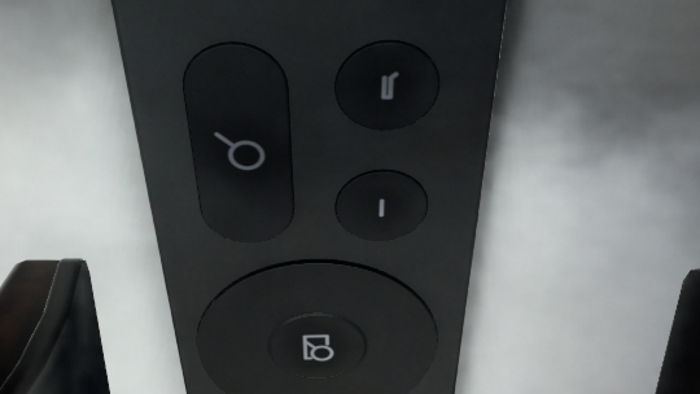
Pixel (214,285) appears at a camera distance of 125 mm.
The range from the camera to pixel (296,245) is 120 mm.
Comparing how far pixel (170,52) and pixel (421,301) are from the camera, the nearer is pixel (170,52).
The z-distance from the camera to pixel (551,250) is 134 mm.
The camera depth at pixel (257,331) is 131 mm.
Pixel (580,52) has a depth from the camera of 111 mm.
Pixel (257,331) lies at a distance from pixel (421,301) of about 27 mm.
